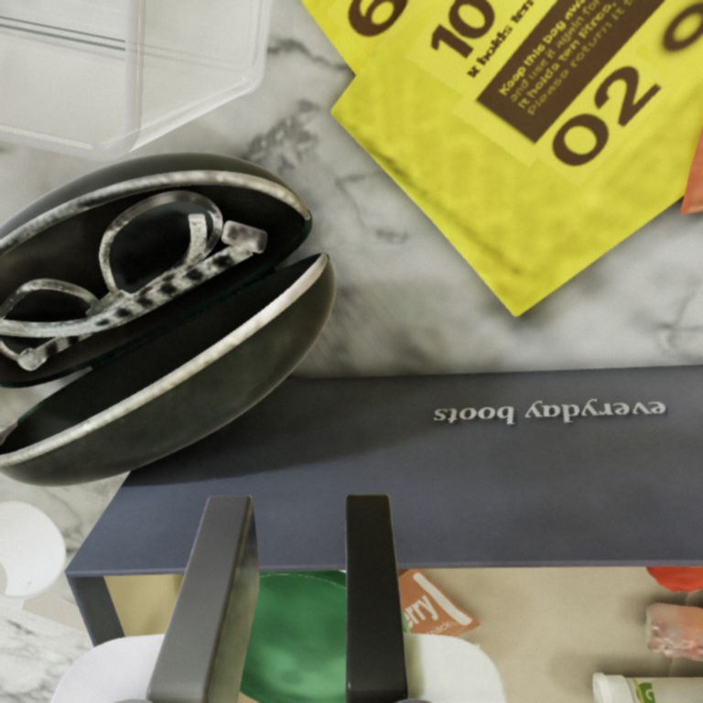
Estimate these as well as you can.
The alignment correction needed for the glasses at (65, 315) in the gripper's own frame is 0.110 meters left and 0.025 meters down.
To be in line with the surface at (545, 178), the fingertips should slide 0.080 meters right.
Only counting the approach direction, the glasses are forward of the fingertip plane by 0.159 meters.
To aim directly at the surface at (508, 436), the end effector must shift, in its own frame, down.
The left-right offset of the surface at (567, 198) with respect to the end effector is 0.089 meters right.
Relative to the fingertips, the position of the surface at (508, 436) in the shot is higher.
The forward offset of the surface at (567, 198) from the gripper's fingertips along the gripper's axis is 0.156 meters.
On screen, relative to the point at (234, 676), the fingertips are higher.
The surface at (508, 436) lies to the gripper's right.
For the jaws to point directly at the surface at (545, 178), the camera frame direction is up.
